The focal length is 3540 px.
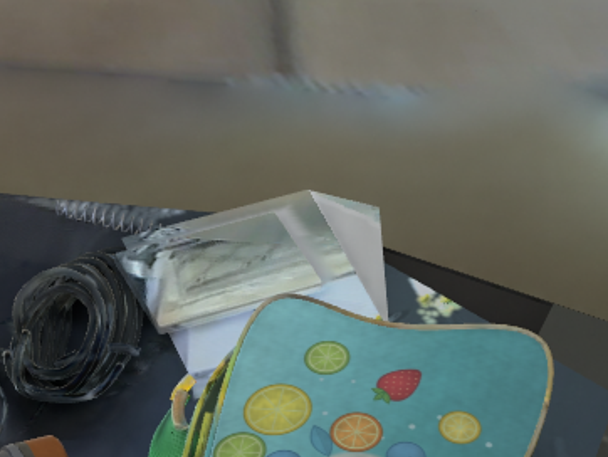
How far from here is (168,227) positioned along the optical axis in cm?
253.4

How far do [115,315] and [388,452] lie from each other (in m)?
0.31

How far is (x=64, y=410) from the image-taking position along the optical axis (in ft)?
7.93

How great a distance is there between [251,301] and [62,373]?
156mm

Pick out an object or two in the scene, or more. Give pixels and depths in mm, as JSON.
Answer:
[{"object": "colourful lunch bag", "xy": [343, 446], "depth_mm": 2214}]

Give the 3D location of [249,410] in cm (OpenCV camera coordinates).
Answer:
(-3.5, 11.6, 224.2)

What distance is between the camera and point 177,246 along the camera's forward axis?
2.51 metres

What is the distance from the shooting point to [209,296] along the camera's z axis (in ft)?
8.10

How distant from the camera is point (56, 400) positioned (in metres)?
2.37

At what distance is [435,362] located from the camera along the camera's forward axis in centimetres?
226.2

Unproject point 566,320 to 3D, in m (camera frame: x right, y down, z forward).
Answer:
(0.187, 0.065, 2.522)

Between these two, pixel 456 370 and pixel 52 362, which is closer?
pixel 456 370

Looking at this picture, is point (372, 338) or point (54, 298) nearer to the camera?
point (372, 338)

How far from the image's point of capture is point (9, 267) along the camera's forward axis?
99.31 inches

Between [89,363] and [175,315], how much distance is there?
0.09 m

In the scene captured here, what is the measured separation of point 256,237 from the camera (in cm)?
251.8

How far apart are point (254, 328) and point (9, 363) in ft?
0.63

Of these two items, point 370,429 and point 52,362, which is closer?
point 370,429
